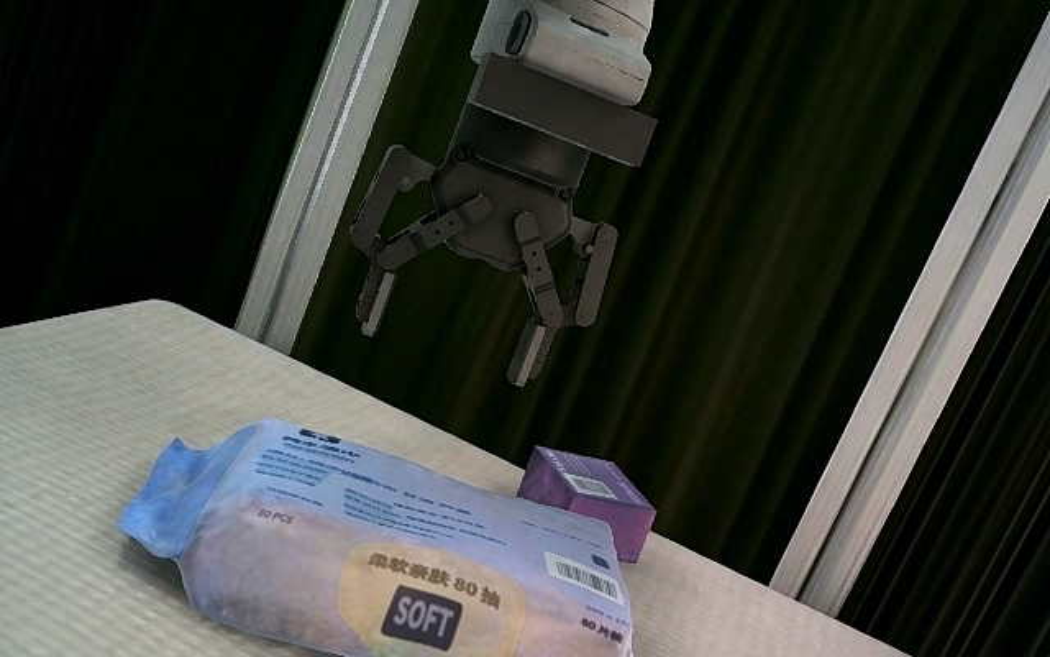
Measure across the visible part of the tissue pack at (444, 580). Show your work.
Actual size: about 24.6 cm
Edge pixels: (143, 489), (631, 637)
Size in pixels = sqrt((631 - 143)^2 + (637 - 489)^2) = 510 px
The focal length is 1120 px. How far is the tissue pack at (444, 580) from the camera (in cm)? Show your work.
Distance from the camera = focal length * actual size / size in pixels = 1120 * 24.6 / 510 = 54.0 cm
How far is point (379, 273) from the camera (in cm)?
61.6
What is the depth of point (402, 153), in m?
0.60
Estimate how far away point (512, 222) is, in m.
0.62
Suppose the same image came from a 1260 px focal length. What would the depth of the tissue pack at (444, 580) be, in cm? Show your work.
Distance from the camera = focal length * actual size / size in pixels = 1260 * 24.6 / 510 = 60.8 cm
